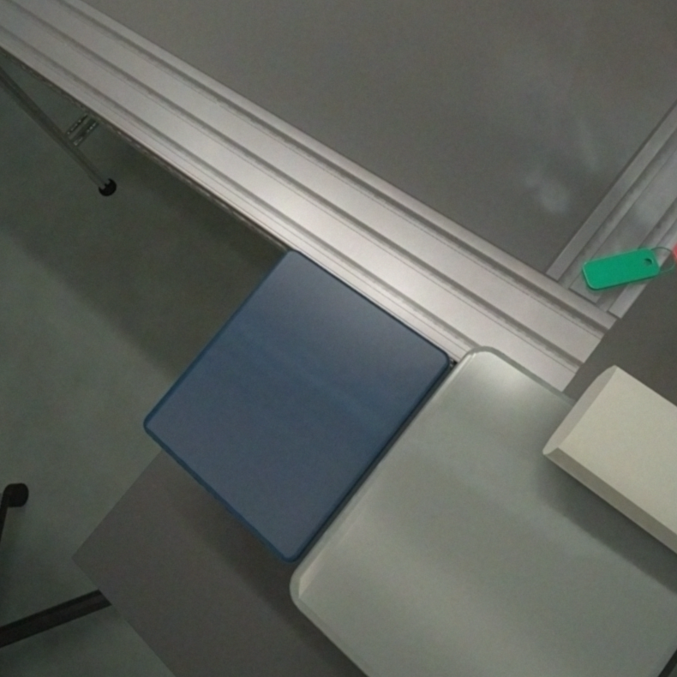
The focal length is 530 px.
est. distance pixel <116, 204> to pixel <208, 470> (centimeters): 134
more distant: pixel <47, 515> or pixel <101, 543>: pixel <47, 515>
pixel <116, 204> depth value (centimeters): 146
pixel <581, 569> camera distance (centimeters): 22
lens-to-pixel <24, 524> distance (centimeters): 121
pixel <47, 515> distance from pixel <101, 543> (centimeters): 96
